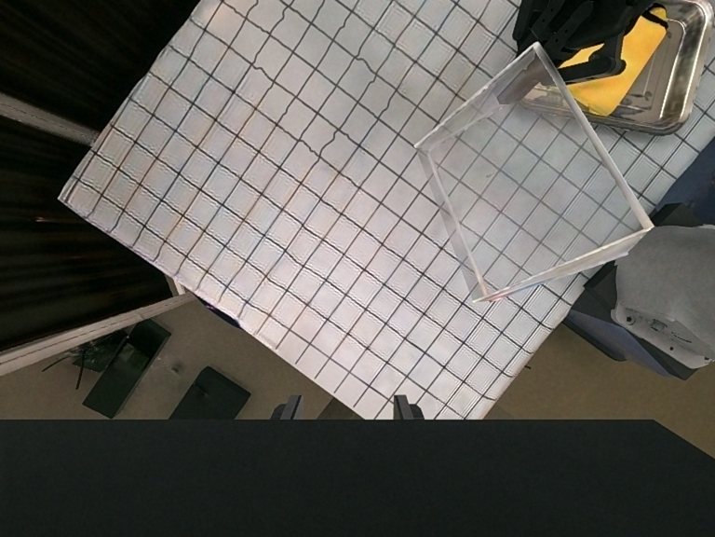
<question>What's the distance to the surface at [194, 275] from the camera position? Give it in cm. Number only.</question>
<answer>53.0</answer>
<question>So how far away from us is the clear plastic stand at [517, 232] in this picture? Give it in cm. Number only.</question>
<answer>30.8</answer>
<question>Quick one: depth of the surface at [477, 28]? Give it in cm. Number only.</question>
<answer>49.3</answer>
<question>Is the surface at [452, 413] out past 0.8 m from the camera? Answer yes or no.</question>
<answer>no</answer>
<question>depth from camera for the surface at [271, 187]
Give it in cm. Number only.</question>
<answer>51.7</answer>
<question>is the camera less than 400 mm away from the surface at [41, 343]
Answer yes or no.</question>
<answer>no</answer>
